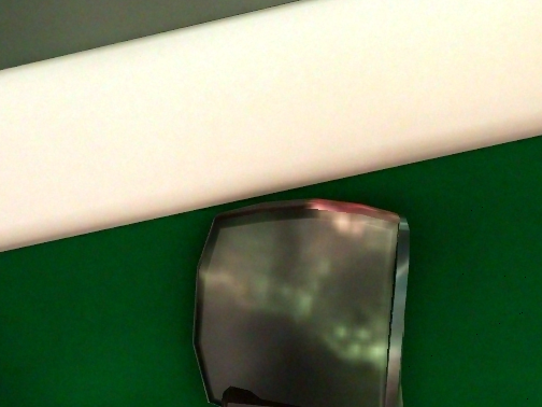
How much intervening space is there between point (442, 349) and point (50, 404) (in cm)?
9.8

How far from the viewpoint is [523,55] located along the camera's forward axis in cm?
15.8

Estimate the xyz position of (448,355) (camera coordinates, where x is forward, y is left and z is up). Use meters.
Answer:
(0.177, -0.043, -0.037)

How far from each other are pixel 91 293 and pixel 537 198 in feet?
0.355

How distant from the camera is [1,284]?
0.176 m

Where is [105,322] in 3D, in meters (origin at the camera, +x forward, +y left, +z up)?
(0.177, 0.040, -0.029)

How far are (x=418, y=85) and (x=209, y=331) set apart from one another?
0.071 metres

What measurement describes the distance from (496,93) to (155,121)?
0.245ft

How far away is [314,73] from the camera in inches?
6.28

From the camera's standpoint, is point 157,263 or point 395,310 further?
point 157,263

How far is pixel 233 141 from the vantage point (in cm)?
16.2

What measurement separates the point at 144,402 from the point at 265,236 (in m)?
0.056

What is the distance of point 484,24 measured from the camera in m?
0.158

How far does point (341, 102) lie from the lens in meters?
0.160

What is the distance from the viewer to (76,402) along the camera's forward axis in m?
0.180

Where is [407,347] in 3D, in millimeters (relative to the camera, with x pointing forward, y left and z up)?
(177, -33, -35)

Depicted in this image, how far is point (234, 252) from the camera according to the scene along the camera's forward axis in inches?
6.37

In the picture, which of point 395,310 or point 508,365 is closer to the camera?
point 395,310

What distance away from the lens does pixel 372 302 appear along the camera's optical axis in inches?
6.10

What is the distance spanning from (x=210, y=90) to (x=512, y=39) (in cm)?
6.6
